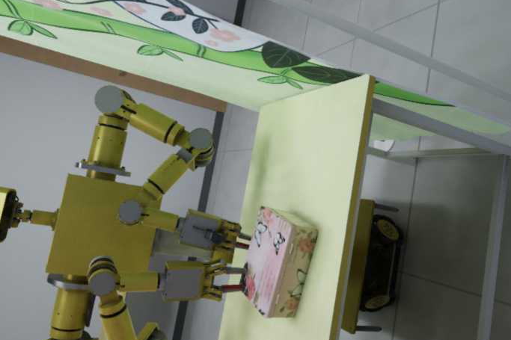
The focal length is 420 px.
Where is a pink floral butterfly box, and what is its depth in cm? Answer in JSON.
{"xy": [277, 290], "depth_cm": 102.1}
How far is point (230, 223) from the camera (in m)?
1.20
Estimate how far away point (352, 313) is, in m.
1.56
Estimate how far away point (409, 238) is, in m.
1.75
